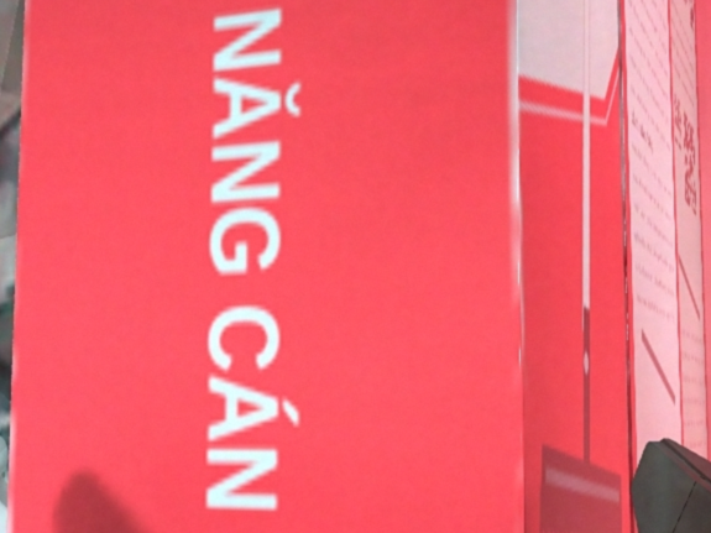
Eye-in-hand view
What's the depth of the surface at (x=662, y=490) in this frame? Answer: Estimated at 140 millimetres.
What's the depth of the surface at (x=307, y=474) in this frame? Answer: Estimated at 158 millimetres.
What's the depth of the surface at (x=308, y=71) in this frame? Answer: Estimated at 165 millimetres.
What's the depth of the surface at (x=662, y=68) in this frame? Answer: Estimated at 284 millimetres.
